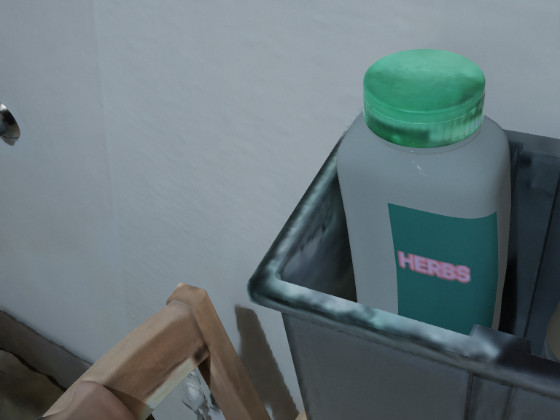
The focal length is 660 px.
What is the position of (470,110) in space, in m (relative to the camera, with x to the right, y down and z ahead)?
(0.089, -0.046, 0.308)

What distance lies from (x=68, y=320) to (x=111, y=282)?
1.019 feet

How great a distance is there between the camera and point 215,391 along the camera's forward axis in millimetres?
737

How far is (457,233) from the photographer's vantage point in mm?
330

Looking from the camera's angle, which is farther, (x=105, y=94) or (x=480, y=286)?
(x=105, y=94)

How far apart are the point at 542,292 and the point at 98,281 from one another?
77.5 centimetres

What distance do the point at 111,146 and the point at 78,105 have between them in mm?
58

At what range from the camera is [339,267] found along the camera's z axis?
399 millimetres

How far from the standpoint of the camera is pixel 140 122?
2.276 feet

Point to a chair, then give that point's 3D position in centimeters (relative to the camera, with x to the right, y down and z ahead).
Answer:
(126, 364), at (-13.8, 13.9, 59.6)

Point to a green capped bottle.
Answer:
[436,254]

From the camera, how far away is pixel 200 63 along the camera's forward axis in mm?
579

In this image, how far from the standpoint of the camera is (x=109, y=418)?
569 mm

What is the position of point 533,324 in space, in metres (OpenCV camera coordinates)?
(0.174, 0.078, 0.453)

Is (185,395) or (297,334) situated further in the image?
(185,395)

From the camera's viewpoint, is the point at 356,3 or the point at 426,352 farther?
the point at 356,3

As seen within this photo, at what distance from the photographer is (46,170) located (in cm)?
90.2

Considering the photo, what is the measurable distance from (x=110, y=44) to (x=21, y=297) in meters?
0.882

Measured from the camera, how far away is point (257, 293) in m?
0.308
